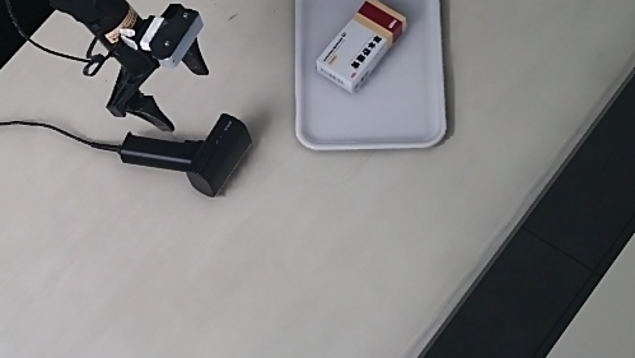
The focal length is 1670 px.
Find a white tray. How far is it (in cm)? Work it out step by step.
Location: (360, 117)
Endpoints: (295, 66), (442, 63)
Apparent span = √((442 − 295)² + (66 − 63)²) = 147 px
Actual span ≈ 19.6 cm
Depth = focal length × actual span / apparent span = 1670 × 19.6 / 147 = 222.7 cm
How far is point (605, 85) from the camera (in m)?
2.201
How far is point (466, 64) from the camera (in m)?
2.243
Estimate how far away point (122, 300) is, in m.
2.134
